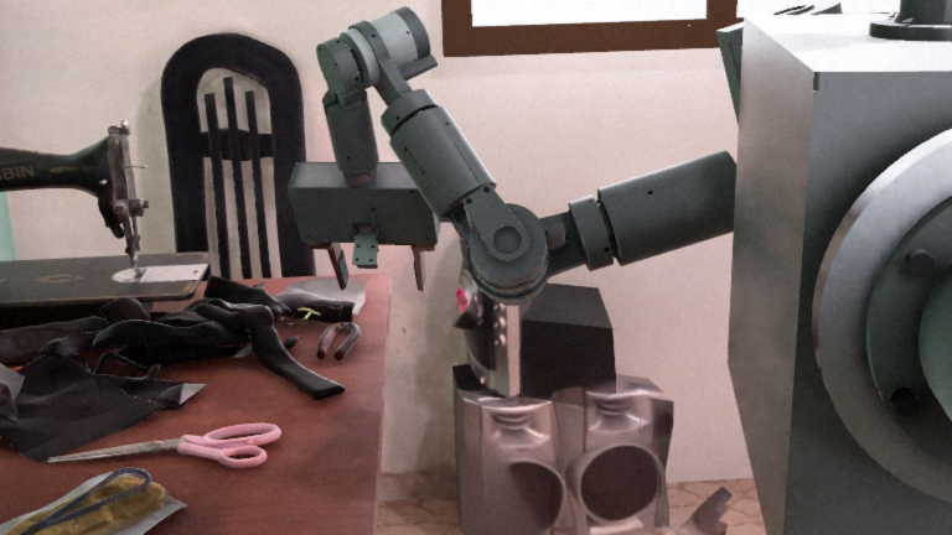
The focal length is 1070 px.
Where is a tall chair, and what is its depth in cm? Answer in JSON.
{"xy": [234, 48], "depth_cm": 218.2}
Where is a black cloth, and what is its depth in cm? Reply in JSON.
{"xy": [63, 389], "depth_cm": 121.0}
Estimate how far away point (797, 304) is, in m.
0.473
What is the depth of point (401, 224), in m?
1.183
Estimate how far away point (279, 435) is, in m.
1.084
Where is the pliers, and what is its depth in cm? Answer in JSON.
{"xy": [355, 336], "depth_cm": 133.3}
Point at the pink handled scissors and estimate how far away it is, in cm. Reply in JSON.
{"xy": [208, 445], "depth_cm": 106.8}
